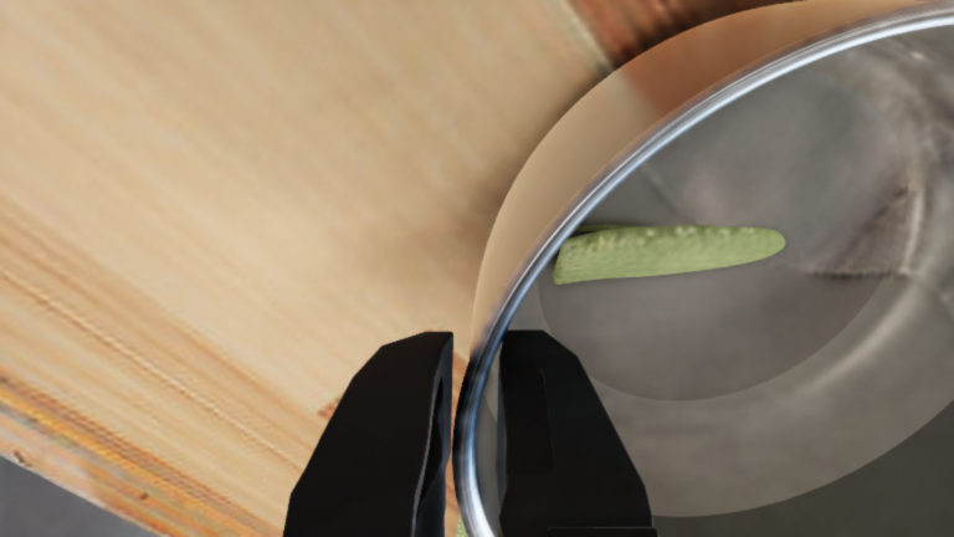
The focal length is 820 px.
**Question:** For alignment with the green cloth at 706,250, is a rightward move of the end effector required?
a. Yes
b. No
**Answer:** a

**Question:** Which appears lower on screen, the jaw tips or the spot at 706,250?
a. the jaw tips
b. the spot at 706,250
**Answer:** a

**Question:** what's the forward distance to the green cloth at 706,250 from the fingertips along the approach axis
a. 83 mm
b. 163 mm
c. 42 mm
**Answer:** c

